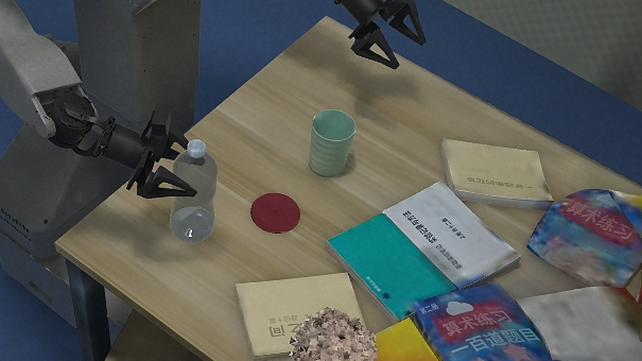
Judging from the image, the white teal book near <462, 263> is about 0.21 m long.
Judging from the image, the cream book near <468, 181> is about 0.19 m long.
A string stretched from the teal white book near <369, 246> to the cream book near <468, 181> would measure 0.25 m.
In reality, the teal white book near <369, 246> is 0.18 m wide.
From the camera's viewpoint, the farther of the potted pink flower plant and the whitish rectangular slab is the whitish rectangular slab.
